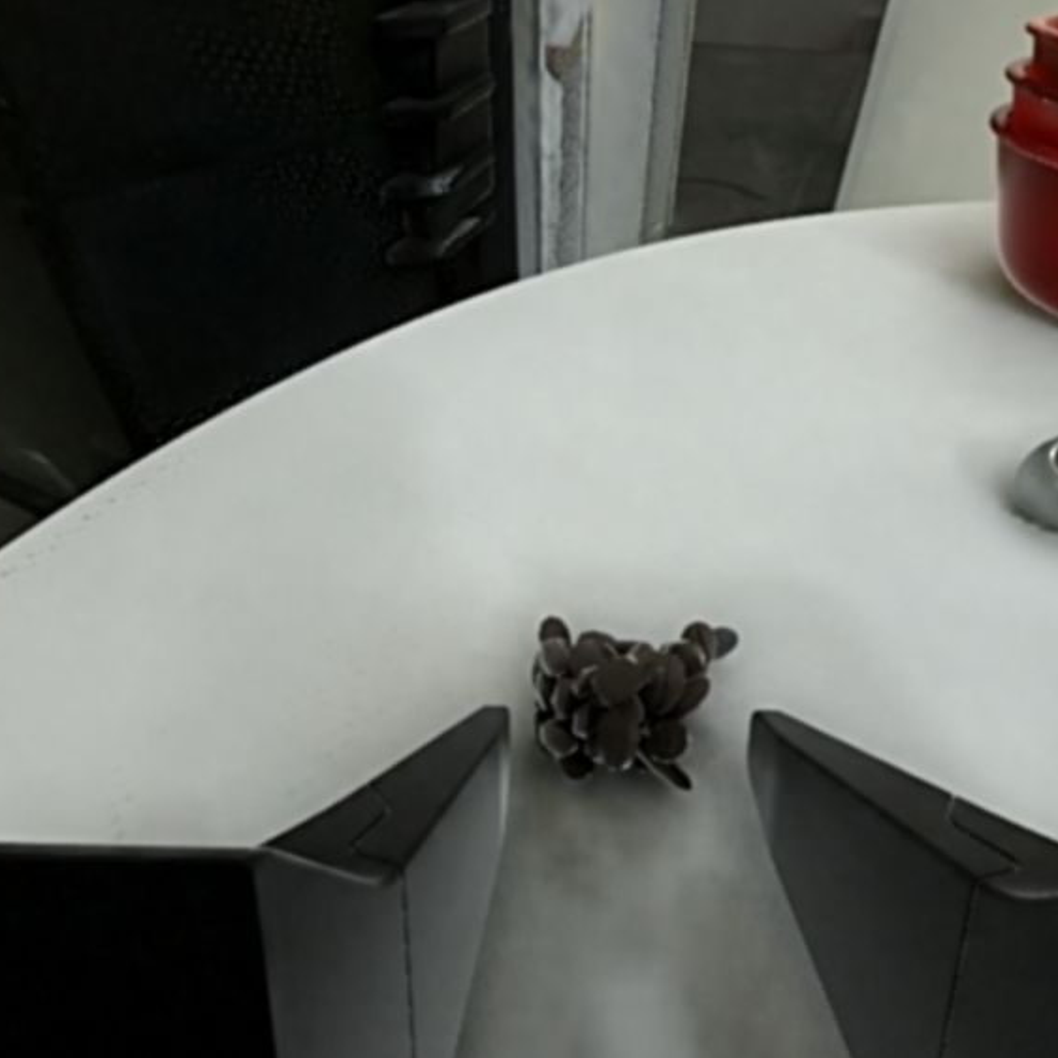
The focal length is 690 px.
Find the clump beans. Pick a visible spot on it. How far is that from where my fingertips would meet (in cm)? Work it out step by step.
Where the fingertips would meet: pixel (629, 742), depth ≈ 11.0 cm
Clump beans: pixel (592, 725), depth ≈ 11.0 cm
Forward = object depth − fingertip depth = 11.0 − 11.0 = 0.0 cm
Right of the fingertips ≈ -0.6 cm
Down from the fingertips ≈ -0.2 cm
Straight-line distance = √(forward² + right² + down²) = √(0.0² + (-0.6)² + (-0.2)²) = 0.6 cm
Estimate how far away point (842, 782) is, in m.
0.08
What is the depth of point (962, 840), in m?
0.06
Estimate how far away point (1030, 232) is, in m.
0.25
